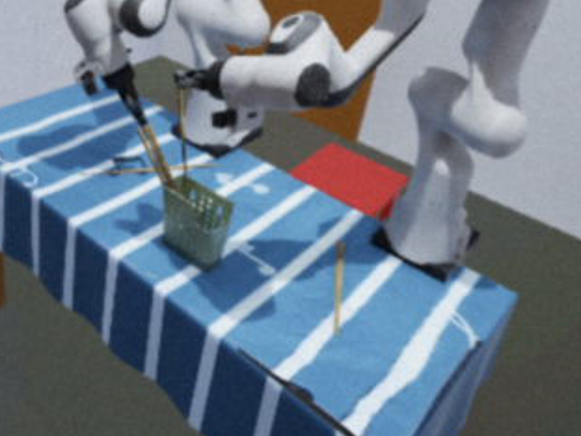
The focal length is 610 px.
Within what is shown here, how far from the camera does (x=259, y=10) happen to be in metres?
1.42

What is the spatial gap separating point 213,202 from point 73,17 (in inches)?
18.84

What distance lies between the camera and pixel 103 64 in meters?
1.25

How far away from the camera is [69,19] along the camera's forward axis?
1.18 metres

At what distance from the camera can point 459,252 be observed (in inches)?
56.13

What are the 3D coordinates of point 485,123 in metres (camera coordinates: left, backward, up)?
(-0.348, -1.155, 0.171)

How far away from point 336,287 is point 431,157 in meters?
0.32

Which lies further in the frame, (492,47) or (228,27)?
(228,27)

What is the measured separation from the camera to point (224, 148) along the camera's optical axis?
1.61 meters

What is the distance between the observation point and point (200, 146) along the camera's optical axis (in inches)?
63.84

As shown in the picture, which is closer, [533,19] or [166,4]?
[533,19]

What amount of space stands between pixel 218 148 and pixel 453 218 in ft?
1.98

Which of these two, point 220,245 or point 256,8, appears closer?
point 220,245

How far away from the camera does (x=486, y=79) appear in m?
1.15

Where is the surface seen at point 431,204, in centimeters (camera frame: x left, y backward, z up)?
(-28.2, -131.6, 3.2)

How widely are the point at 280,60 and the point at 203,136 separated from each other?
0.70 metres

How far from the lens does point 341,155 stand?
216.2cm

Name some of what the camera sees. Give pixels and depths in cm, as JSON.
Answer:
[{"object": "light green perforated chopstick holder", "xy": [187, 235], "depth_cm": 124.1}]
